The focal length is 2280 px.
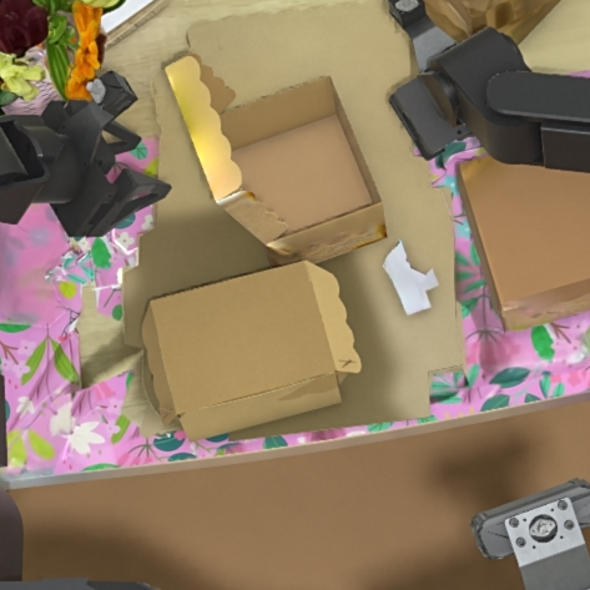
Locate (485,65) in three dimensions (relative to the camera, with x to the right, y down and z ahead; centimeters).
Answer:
(15.9, -19.1, 190.1)

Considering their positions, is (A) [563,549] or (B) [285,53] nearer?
(A) [563,549]

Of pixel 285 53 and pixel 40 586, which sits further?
pixel 285 53

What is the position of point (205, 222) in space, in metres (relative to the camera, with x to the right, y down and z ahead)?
(-0.083, -0.067, 2.108)

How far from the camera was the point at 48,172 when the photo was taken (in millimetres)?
1839

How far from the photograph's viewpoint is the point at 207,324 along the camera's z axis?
1.98 meters

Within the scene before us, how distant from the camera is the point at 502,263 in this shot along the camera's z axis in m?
1.98

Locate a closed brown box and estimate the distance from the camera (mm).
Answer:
(298, 313), 1979 mm

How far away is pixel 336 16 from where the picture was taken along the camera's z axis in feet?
7.17

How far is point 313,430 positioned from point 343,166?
0.26 meters

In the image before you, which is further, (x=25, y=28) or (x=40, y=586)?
(x=25, y=28)

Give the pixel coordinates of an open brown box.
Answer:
(304, 208)

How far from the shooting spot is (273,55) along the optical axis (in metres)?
2.18

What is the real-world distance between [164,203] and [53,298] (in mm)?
136

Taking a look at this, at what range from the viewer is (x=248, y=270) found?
208.2 cm

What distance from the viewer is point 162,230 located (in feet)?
6.92

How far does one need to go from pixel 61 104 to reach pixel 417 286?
14.46 inches

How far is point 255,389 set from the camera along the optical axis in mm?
1953

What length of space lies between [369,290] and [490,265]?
132mm
